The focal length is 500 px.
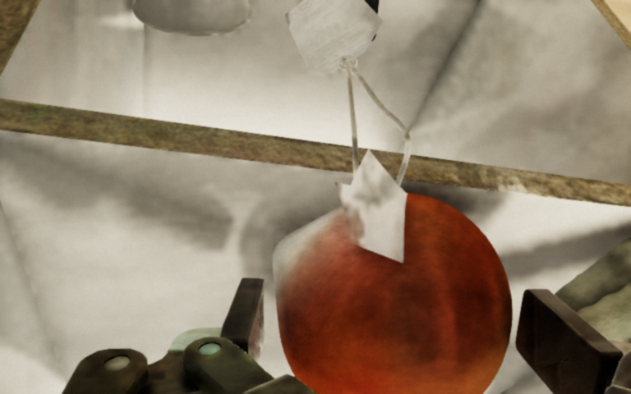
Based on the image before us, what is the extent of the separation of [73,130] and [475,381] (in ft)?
0.443

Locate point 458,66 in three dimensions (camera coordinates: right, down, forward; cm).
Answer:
(13.6, -12.4, 47.1)

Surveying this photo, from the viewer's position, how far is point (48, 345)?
0.239 meters

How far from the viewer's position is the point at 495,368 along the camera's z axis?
148 mm

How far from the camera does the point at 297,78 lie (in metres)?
0.497

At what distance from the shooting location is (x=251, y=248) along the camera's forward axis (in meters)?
0.190

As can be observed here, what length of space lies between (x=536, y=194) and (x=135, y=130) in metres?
0.137

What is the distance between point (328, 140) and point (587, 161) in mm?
310

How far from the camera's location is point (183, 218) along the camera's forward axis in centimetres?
17.3

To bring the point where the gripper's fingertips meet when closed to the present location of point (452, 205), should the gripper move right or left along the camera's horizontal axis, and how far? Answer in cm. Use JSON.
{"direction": "right", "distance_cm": 2.5}

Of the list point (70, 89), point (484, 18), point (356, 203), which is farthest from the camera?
point (484, 18)

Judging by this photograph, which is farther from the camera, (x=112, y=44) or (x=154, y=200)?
(x=112, y=44)

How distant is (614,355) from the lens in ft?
0.387

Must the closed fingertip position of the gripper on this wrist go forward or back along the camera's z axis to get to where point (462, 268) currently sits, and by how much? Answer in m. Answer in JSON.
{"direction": "back", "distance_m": 0.033}

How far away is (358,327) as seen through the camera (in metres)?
0.130

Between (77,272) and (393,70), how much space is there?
382 mm

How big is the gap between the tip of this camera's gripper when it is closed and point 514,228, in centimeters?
6.1

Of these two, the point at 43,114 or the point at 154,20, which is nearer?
the point at 43,114

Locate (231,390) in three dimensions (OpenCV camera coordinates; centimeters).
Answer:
(-1.6, 3.7, 9.5)

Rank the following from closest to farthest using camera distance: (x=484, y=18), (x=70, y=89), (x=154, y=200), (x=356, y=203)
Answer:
1. (x=356, y=203)
2. (x=154, y=200)
3. (x=70, y=89)
4. (x=484, y=18)

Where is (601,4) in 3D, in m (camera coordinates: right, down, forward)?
(0.181, -0.122, 0.313)

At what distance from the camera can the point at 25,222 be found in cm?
16.8

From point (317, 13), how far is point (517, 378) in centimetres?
27.6

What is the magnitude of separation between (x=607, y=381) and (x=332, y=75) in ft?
1.372

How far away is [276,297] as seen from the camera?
16.3 cm

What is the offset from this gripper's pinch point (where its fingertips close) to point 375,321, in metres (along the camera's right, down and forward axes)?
(-0.009, 0.000, -0.040)

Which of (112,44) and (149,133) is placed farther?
(112,44)
